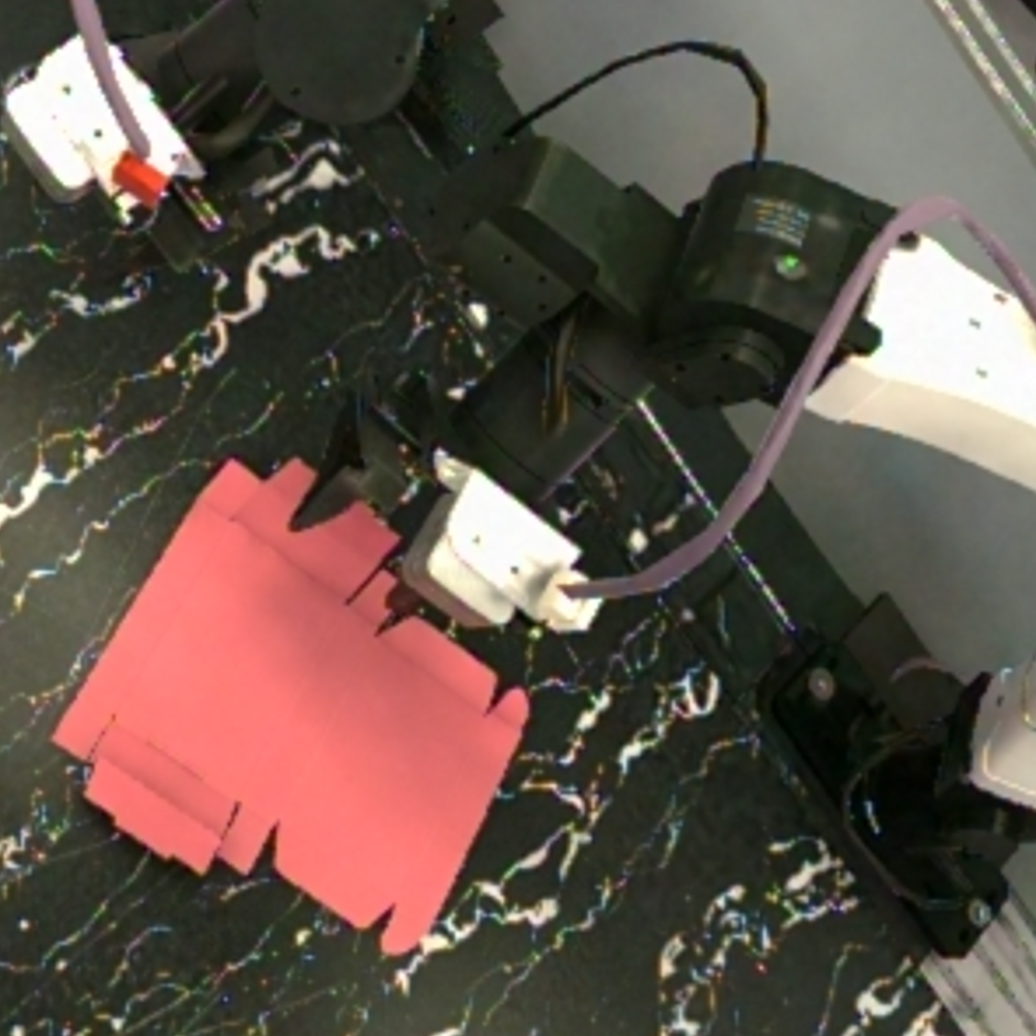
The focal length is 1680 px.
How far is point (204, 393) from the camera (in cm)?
90.3
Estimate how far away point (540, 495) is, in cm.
71.9
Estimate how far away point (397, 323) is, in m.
0.968
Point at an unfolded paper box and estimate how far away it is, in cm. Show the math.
Position in the image: (239, 705)
Endpoints: (136, 600), (486, 814)
Span in the image = sqrt((486 - 136)^2 + (814 - 600)^2) = 410 px
True span ≈ 22.8 cm
Distance = focal length * true span / span in the image = 1680 * 22.8 / 410 = 93.4 cm
